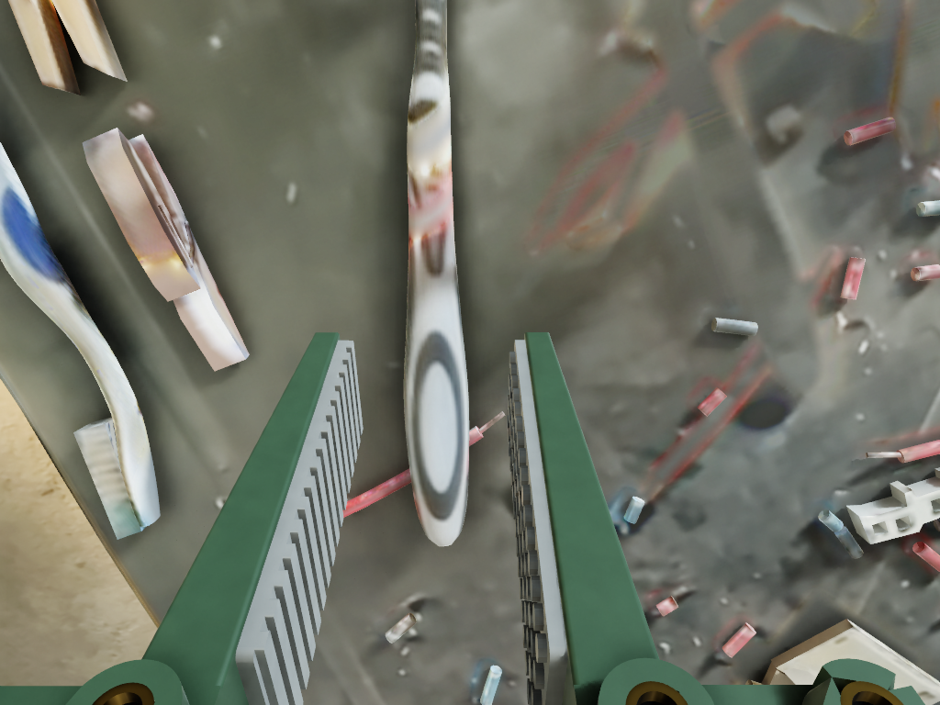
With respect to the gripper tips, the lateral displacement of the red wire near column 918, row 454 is 12.7 centimetres to the right.
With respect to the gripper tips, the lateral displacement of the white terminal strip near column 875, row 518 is 11.5 centimetres to the right.
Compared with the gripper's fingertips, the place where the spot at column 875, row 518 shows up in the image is lower.
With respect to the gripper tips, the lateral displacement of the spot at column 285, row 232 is 3.9 centimetres to the left.
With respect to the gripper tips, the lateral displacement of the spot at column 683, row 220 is 6.1 centimetres to the right.
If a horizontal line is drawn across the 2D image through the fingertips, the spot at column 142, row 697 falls below it.
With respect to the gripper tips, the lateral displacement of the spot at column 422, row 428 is 0.4 centimetres to the left.
